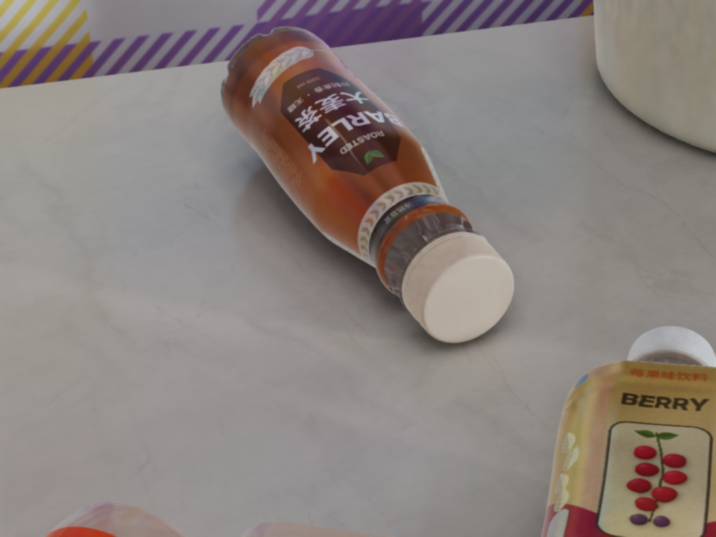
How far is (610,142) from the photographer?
87.9 cm

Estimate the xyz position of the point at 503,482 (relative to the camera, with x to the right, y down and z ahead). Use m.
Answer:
(0.049, 0.073, 0.674)

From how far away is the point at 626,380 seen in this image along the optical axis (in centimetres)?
60.9

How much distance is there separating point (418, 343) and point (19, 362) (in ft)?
0.492

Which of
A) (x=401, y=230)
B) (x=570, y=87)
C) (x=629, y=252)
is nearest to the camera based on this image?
(x=401, y=230)

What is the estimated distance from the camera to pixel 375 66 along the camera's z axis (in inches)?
37.49

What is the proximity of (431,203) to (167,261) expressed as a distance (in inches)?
4.72

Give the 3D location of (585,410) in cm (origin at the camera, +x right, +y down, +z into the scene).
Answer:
(6.9, 4.3, 60.1)

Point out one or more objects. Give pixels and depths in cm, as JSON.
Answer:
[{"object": "brown drink bottle", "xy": [294, 86], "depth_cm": 81.5}]

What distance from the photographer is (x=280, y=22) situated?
3.421 feet

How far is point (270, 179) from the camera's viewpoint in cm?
86.1

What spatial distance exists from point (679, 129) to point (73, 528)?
1.316 ft

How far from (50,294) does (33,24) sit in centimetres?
26.8

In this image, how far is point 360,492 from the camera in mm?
672

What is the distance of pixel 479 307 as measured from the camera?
0.739 meters

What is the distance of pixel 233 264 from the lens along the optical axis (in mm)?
801

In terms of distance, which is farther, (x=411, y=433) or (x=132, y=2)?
(x=132, y=2)
